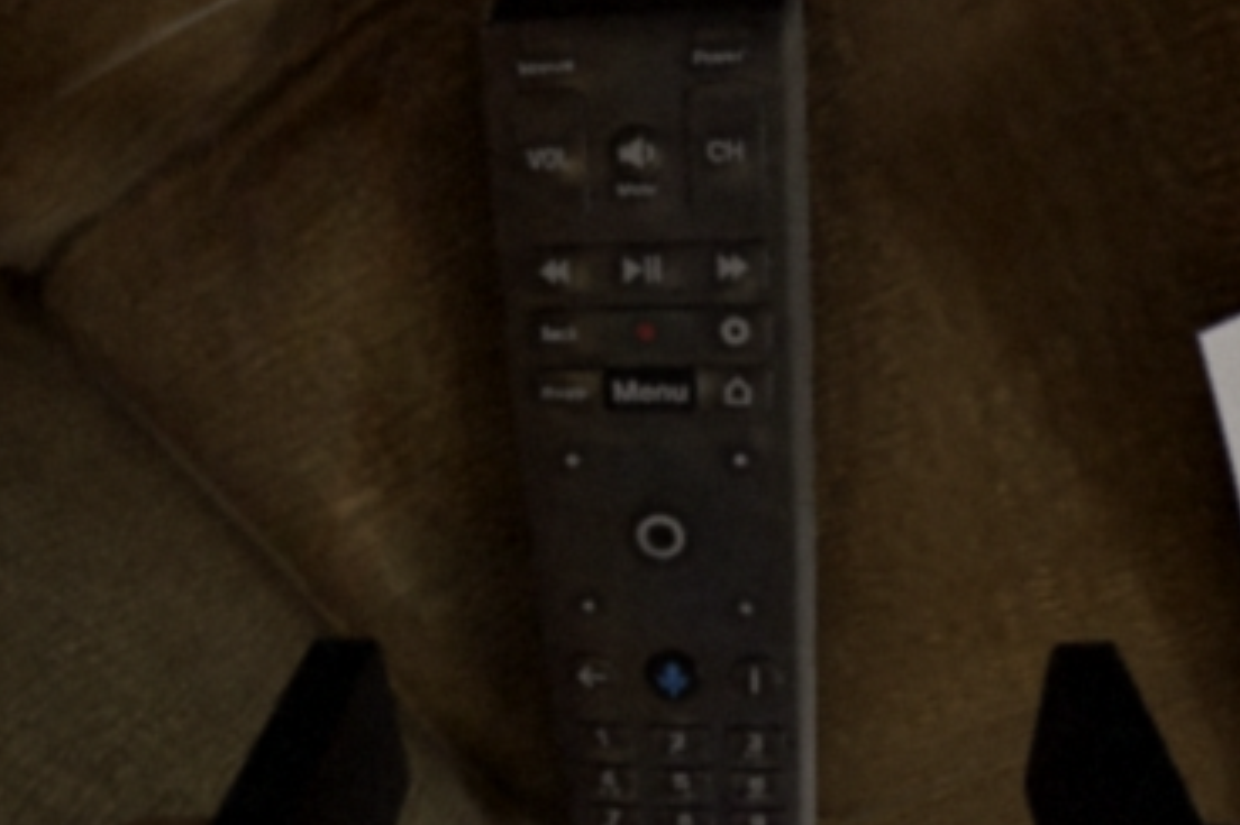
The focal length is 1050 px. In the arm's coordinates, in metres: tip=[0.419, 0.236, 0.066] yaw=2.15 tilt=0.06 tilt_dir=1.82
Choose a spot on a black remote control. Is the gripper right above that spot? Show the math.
Black remote control: pixel (675, 762)
Where the gripper would land: (701, 471)
Gap right in the image ≈ -0.006 m
Gap up in the image ≈ -0.057 m
Image right, in the arm's axes = (cos(yaw), sin(yaw)) = (cos(2.15), sin(2.15)) = (-0.547, 0.837)
Image up, in the arm's axes = (-sin(yaw), cos(yaw)) = (-0.837, -0.547)
Move = gap right × image right + gap up × image up = -0.006 × (-0.547, 0.837) + (-0.057) × (-0.837, -0.547) = (0.051, 0.026) m
Target = tip + move = (0.419, 0.236) + (0.051, 0.026) = (0.470, 0.262) m
Distance to move = √(0.051² + 0.026²) = 0.057 m
Lined up (within 0.02 m)? 0.057 ≥ 0.02, so no
